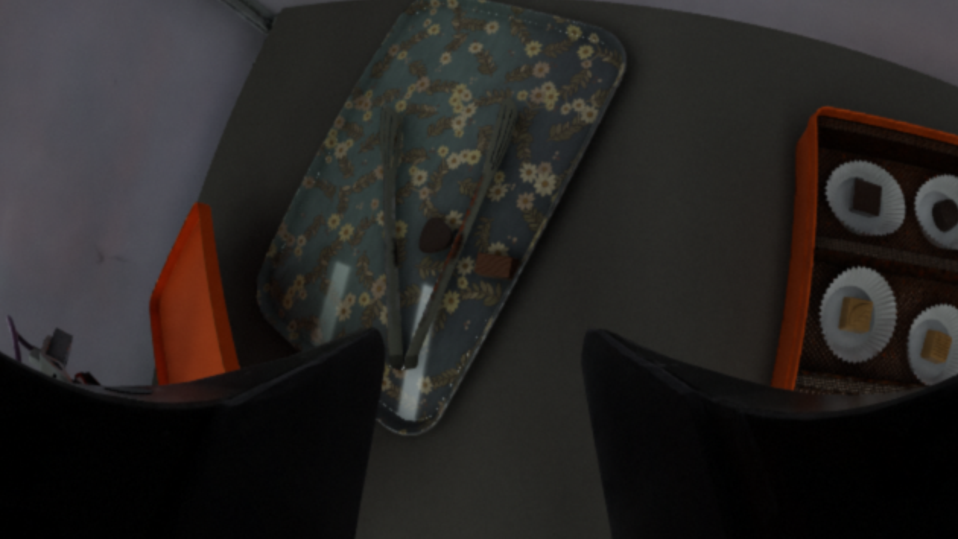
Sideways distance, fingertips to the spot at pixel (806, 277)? 229 millimetres to the right
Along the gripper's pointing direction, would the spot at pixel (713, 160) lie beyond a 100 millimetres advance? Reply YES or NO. YES
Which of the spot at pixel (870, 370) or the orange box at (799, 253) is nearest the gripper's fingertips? The orange box at (799, 253)
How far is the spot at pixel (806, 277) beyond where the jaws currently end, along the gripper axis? 125 millimetres
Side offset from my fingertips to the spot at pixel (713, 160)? 199 millimetres to the right
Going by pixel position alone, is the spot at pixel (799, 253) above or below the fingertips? Above
